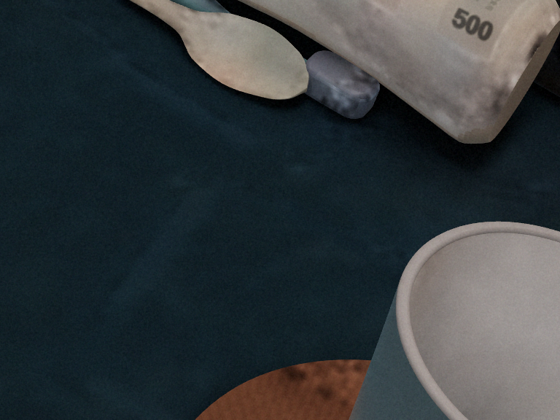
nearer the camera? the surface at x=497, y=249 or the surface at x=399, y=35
It looks like the surface at x=497, y=249 is nearer.
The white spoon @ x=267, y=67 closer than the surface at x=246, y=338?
No
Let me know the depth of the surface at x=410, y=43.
Roughly 20.4 inches from the viewpoint.
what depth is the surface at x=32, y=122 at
About 19.2 inches from the camera.
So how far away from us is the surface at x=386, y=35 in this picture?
It's 20.5 inches away.
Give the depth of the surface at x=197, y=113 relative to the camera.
Maybe 20.3 inches.
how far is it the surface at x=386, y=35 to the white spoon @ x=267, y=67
My estimate is 1.9 inches.
